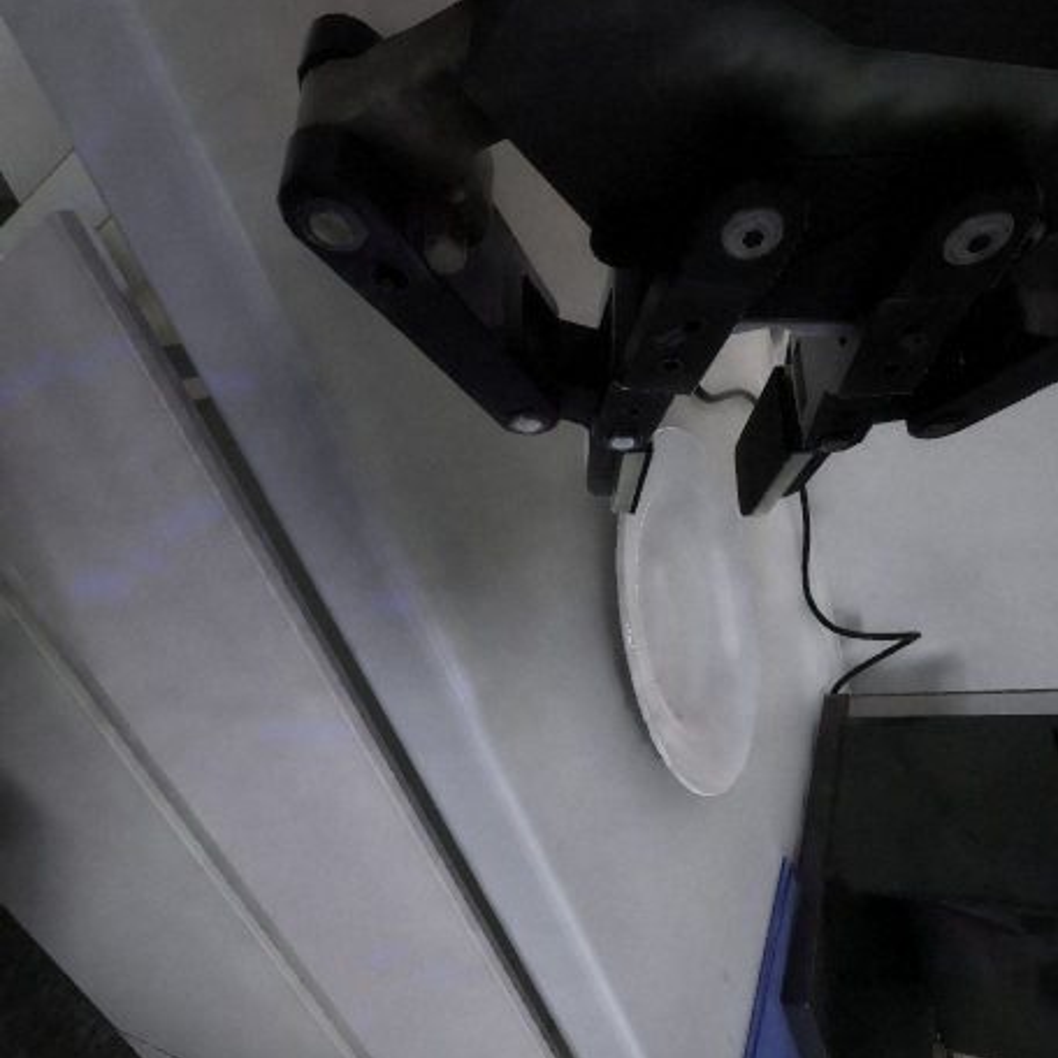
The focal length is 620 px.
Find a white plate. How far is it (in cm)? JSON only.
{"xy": [690, 581], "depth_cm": 34.9}
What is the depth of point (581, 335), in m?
0.117
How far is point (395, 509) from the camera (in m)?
0.173
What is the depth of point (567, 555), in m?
0.248
